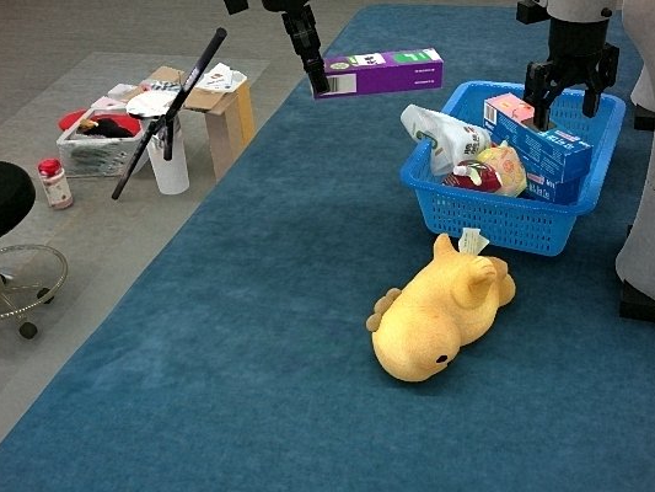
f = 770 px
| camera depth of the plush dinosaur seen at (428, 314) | 90 centimeters |
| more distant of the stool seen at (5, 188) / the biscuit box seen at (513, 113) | the stool |
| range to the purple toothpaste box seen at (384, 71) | 102 centimeters |
